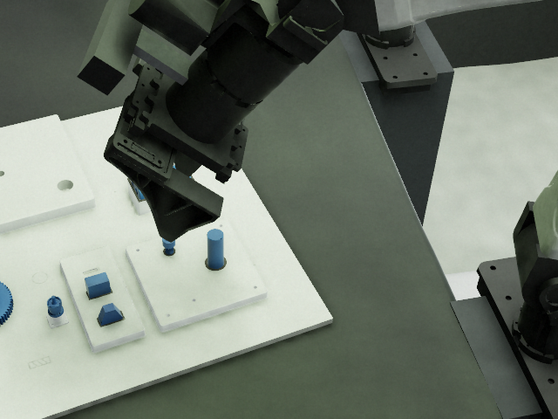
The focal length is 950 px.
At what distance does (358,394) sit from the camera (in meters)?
0.871

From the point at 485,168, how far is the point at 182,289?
55.31 inches

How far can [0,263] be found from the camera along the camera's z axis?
0.957 meters

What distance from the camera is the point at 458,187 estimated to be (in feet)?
7.072

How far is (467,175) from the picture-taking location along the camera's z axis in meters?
2.185

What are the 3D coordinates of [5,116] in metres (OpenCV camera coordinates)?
(-0.321, -0.109, 1.127)

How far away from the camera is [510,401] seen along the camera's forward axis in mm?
874

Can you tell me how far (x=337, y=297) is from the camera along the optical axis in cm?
95.1

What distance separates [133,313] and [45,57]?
1.473 feet

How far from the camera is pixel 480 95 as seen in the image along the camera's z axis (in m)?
2.395

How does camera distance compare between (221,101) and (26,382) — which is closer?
(221,101)

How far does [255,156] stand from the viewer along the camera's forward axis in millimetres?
1093

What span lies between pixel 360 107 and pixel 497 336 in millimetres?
361

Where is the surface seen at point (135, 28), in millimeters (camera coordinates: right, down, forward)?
(-104, -132, 696)

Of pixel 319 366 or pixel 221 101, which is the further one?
pixel 319 366

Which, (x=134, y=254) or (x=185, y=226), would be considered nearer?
(x=185, y=226)

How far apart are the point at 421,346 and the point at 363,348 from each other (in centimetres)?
5.6
